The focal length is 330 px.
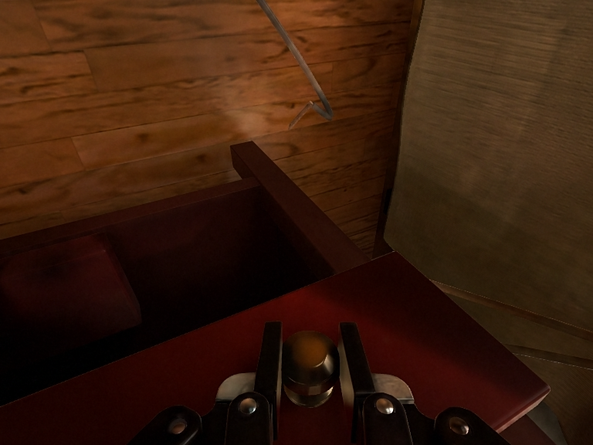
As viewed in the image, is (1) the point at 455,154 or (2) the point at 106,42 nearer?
(2) the point at 106,42

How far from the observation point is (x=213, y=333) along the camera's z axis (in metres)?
0.167

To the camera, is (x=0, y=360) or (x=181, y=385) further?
(x=0, y=360)

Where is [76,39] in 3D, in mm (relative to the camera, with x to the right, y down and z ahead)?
(-268, -222, 404)

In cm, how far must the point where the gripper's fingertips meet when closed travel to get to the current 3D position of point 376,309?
5.2

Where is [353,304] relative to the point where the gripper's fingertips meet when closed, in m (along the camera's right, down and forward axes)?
(0.025, -0.005, 0.040)

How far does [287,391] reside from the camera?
142 mm

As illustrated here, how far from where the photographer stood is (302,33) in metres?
0.523

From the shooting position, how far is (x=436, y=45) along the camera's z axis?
519 mm

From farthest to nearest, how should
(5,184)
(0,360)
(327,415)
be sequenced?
(5,184) → (0,360) → (327,415)

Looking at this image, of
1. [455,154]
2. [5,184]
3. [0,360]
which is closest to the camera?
[0,360]

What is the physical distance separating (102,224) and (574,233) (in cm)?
58.0

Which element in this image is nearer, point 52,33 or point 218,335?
point 218,335

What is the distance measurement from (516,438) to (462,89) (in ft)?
1.505

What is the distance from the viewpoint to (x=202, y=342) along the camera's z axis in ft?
0.535

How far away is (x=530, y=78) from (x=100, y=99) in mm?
553

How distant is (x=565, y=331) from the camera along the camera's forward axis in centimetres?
27.2

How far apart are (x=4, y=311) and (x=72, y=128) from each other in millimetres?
243

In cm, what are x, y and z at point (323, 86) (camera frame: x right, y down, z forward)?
(4.7, -24.0, 58.9)

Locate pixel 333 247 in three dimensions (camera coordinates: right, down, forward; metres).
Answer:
(0.039, 0.026, 0.345)

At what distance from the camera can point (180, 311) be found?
52.0 cm

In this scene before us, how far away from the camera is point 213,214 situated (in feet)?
1.478

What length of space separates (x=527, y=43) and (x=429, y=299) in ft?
1.300

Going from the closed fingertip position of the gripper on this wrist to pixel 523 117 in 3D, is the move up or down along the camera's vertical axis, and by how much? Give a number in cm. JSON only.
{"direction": "up", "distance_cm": 18.6}

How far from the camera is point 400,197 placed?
0.713 metres

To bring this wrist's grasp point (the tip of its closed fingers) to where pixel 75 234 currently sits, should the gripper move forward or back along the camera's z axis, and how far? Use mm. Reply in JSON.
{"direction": "forward", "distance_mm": 241}

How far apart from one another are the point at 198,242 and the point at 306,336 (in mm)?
356
